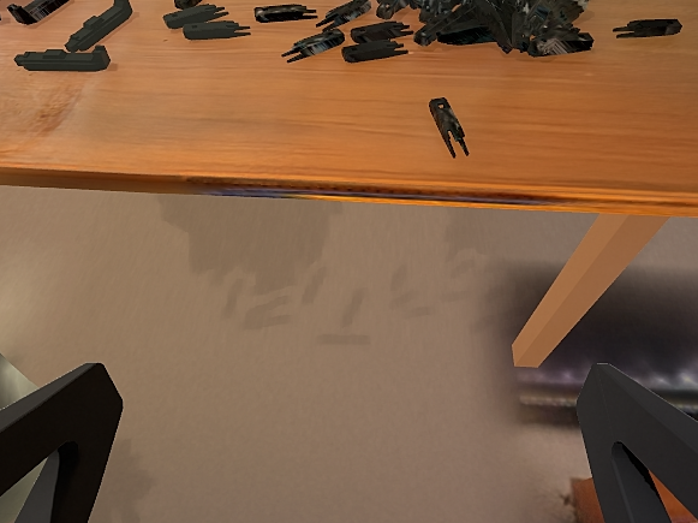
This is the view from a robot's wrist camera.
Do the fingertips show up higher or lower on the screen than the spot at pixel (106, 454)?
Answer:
Higher
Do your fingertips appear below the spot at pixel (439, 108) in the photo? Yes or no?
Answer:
Yes
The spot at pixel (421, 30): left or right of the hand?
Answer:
Right
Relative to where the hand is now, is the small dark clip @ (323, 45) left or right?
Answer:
Left
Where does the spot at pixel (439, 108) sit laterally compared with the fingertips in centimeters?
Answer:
Right: 5.5 cm
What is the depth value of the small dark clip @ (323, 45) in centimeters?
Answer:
38.7 cm
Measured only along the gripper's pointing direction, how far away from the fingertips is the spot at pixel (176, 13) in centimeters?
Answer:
41.1 cm
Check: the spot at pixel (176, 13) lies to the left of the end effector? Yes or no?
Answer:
Yes
